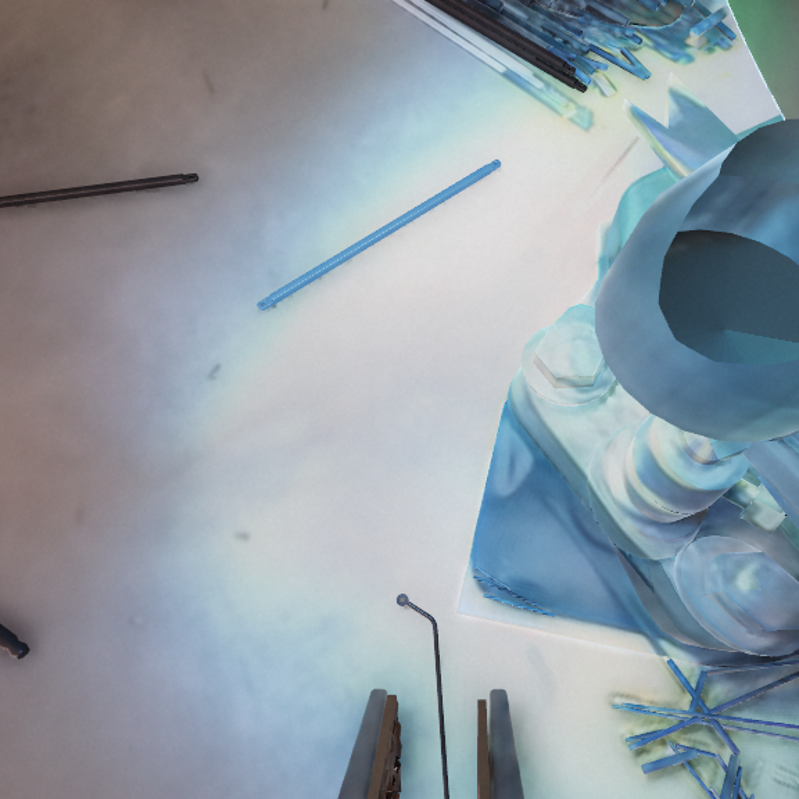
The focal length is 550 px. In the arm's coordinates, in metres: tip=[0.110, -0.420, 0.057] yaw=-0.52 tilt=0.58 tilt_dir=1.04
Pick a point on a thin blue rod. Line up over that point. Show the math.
Thin blue rod: at (303, 280)
Going straight down, the gripper lands at: (440, 733)
Error right in the image ≈ -0.045 m
Error up in the image ≈ 0.127 m
Image right, in the arm's axes = (cos(yaw), sin(yaw)) = (cos(-0.52), sin(-0.52)) = (0.868, -0.497)
Image up, in the arm's axes = (-sin(yaw), cos(yaw)) = (0.497, 0.868)
Move = error right × image right + error up × image up = -0.045 × (0.868, -0.497) + 0.127 × (0.497, 0.868) = (0.024, 0.133) m
Goal = tip + move = (0.110, -0.420) + (0.024, 0.133) = (0.134, -0.287) m
Distance to move = √(0.024² + 0.133²) = 0.135 m
Lined up before the move (within 0.02 m)? 0.135 ≥ 0.02, so no
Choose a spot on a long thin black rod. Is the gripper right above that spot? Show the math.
Long thin black rod: at (6, 642)
Going straight down, the gripper lands at: (440, 733)
Error right in the image ≈ -0.109 m
Error up in the image ≈ 0.021 m
Image right, in the arm's axes = (cos(yaw), sin(yaw)) = (cos(-0.52), sin(-0.52)) = (0.868, -0.497)
Image up, in the arm's axes = (-sin(yaw), cos(yaw)) = (0.497, 0.868)
Move = error right × image right + error up × image up = -0.109 × (0.868, -0.497) + 0.021 × (0.497, 0.868) = (-0.084, 0.072) m
Goal = tip + move = (0.110, -0.420) + (-0.084, 0.072) = (0.026, -0.348) m
Distance to move = √((-0.084)² + 0.072²) = 0.111 m
Lined up (within 0.02 m)? 0.111 ≥ 0.02, so no
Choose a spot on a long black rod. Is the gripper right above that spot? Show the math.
Long black rod: at (551, 65)
Going straight down, the gripper lands at: (440, 733)
Error right in the image ≈ 0.040 m
Error up in the image ≈ 0.222 m
Image right, in the arm's axes = (cos(yaw), sin(yaw)) = (cos(-0.52), sin(-0.52)) = (0.868, -0.497)
Image up, in the arm's axes = (-sin(yaw), cos(yaw)) = (0.497, 0.868)
Move = error right × image right + error up × image up = 0.040 × (0.868, -0.497) + 0.222 × (0.497, 0.868) = (0.145, 0.173) m
Goal = tip + move = (0.110, -0.420) + (0.145, 0.173) = (0.255, -0.247) m
Distance to move = √(0.145² + 0.173²) = 0.226 m
Lined up (within 0.02 m)? 0.226 ≥ 0.02, so no
